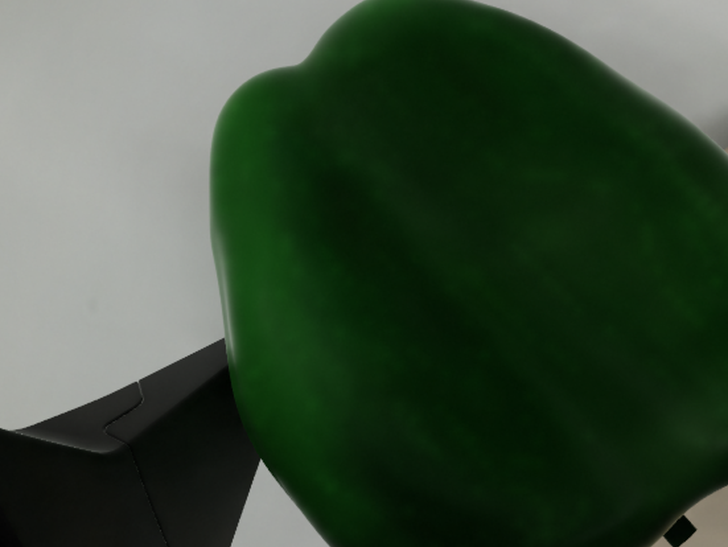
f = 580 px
- depth of the green pepper at [617, 304]
Give it in centimeters. Use a full sentence.
- The z-distance from the camera to the green pepper at [617, 304] is 5.7 cm.
- depth of pixel [330, 534]
Give it in centimeters. Use a full sentence.
- The z-distance from the camera to pixel [330, 534] is 6.7 cm.
- depth of pixel [177, 440]
Give it in centimeters. Use a full sentence.
- The z-distance from the camera to pixel [177, 440] is 7.2 cm.
- depth of pixel [441, 330]
Give it in centimeters. Use a full sentence.
- The z-distance from the camera to pixel [441, 330] is 6.3 cm.
- depth of pixel [234, 334]
Give it in centimeters. Use a full sentence.
- The z-distance from the camera to pixel [234, 334] is 7.3 cm.
